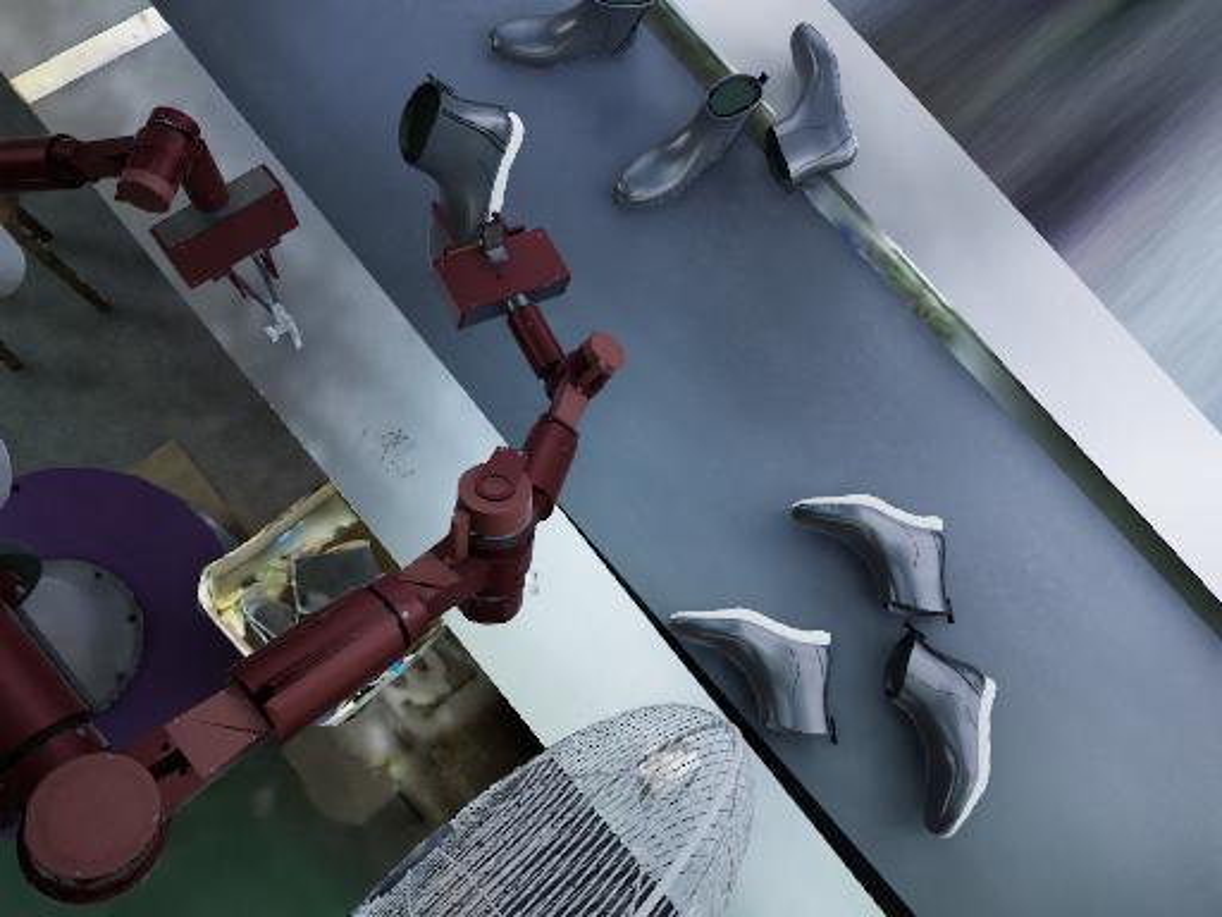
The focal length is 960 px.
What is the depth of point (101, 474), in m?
1.54
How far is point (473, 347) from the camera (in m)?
1.45
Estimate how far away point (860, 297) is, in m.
1.57
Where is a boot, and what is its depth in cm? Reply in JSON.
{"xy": [800, 708], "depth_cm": 132.5}
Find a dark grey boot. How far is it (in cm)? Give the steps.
Location: (473, 168)
Edges: (399, 139), (505, 187)
Size in the image = √((505 - 399)² + (187 - 139)²) = 116 px
Physical size ≈ 14.7 cm
Depth = focal length × physical size / size in the image = 960 × 14.7 / 116 = 121.7 cm
